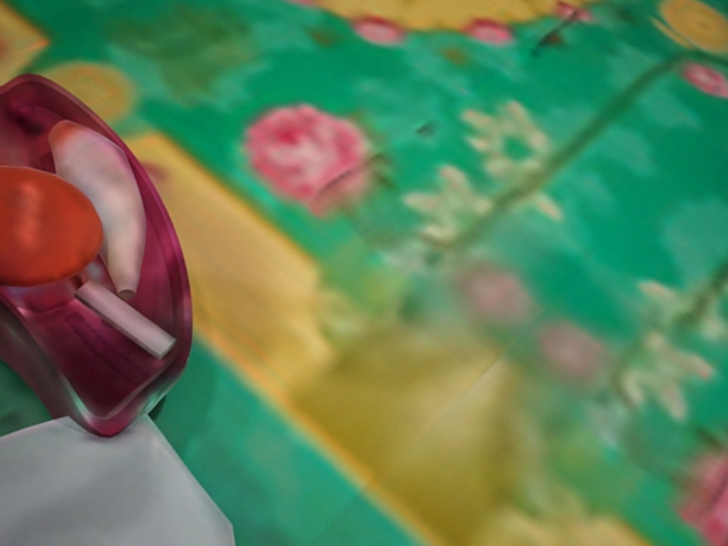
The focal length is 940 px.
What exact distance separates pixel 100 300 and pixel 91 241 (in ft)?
0.091

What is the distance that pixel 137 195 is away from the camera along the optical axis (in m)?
0.464

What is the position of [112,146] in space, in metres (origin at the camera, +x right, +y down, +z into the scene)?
(-0.126, -0.063, 0.471)

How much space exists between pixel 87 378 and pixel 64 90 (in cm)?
17.4

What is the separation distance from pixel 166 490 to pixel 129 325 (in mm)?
84

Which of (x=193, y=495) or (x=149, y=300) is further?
(x=149, y=300)

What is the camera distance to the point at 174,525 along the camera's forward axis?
0.348 m

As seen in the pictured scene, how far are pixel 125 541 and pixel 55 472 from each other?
4.4 centimetres

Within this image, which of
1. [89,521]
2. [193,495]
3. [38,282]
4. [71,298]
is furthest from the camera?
[71,298]

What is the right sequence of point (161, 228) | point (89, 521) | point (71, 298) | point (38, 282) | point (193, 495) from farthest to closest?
point (161, 228) > point (71, 298) > point (38, 282) > point (193, 495) > point (89, 521)

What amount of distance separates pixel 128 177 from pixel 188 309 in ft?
0.238

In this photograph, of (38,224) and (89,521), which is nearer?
(89,521)

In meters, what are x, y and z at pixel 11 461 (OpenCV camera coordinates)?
(-0.132, 0.070, 0.352)

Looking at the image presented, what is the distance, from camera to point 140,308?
0.463m

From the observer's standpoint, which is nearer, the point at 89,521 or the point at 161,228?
the point at 89,521

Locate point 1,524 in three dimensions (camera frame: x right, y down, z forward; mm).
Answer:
(-121, 84, 313)

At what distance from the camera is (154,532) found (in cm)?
33.5

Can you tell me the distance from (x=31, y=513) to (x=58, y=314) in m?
0.131

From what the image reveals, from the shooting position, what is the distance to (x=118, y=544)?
32.1 centimetres

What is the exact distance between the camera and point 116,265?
438mm

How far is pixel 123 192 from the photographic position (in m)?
0.456

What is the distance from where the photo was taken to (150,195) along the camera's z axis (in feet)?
1.582

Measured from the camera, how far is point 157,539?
0.332 metres
